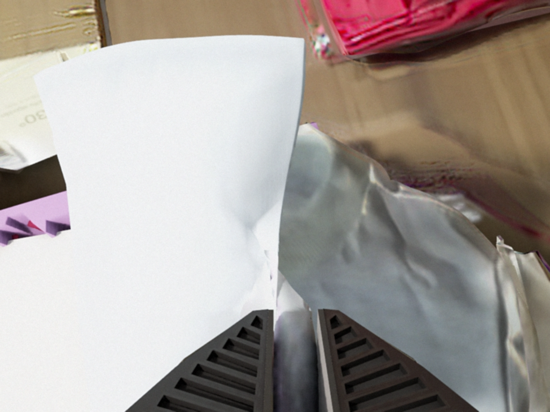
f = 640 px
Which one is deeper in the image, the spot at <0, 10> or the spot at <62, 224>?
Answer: The spot at <0, 10>
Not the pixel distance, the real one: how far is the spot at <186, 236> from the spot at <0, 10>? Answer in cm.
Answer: Around 28 cm
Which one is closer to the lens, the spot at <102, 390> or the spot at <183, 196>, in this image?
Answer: The spot at <183, 196>
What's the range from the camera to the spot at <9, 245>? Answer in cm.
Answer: Around 30 cm
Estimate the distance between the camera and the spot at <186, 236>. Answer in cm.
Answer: Around 15 cm
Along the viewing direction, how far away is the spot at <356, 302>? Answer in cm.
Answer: Around 25 cm
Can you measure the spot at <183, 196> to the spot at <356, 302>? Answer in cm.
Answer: Around 12 cm
